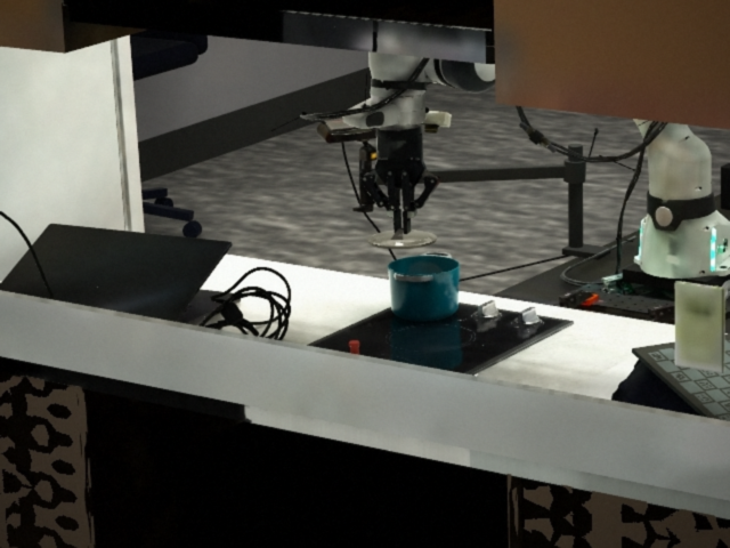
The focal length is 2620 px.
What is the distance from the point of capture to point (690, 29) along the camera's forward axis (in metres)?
3.251

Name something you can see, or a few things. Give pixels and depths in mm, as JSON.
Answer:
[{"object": "coiled black cable", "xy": [236, 316], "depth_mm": 4091}, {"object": "white panel", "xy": [128, 176], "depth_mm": 4864}, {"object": "lid", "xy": [389, 236], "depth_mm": 4221}, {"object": "blue pot", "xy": [431, 285], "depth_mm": 4141}]

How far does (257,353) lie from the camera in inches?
149.05

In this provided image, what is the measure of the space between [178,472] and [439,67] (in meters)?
0.757

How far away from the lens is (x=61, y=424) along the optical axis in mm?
4061

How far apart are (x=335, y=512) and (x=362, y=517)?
0.047 metres

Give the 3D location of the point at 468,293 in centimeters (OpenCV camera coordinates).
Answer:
(17.0, 3.3, 432.7)

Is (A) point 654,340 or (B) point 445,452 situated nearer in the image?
(B) point 445,452

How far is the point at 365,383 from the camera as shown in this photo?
368.4 cm

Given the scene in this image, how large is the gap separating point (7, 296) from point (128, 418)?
0.888 ft

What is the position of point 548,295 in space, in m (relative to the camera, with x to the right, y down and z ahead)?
(0.333, 0.038, 4.763)

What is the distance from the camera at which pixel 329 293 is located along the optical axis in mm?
4355

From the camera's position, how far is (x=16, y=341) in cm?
406.3

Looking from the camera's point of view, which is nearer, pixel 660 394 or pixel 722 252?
pixel 660 394

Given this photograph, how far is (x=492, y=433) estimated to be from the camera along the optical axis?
140.89 inches

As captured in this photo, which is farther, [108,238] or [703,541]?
[108,238]

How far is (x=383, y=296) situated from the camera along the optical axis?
4331 millimetres

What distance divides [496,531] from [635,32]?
2.758 ft
